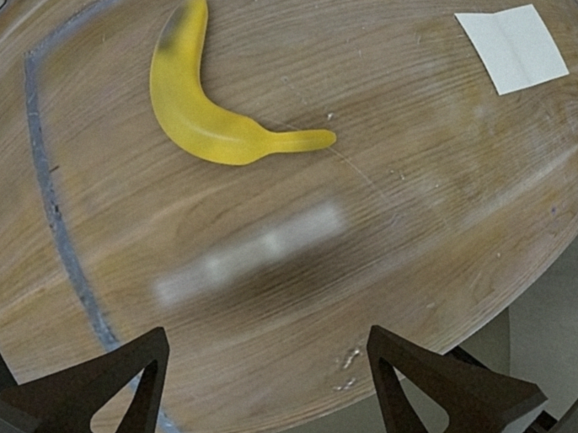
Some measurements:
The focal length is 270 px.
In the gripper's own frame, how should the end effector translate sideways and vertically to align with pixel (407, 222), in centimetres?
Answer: Shift 11.0cm right and 1.9cm up.
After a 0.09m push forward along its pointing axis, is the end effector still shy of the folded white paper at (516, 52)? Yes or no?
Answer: Yes
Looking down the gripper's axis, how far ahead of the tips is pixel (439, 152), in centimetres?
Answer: It's 11.3cm.
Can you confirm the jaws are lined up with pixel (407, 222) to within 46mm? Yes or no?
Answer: No
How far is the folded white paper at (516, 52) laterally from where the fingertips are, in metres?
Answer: I'd say 0.292m right.
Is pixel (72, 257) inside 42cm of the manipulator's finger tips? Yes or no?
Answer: Yes
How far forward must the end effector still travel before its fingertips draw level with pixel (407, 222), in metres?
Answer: 0.098m or so.
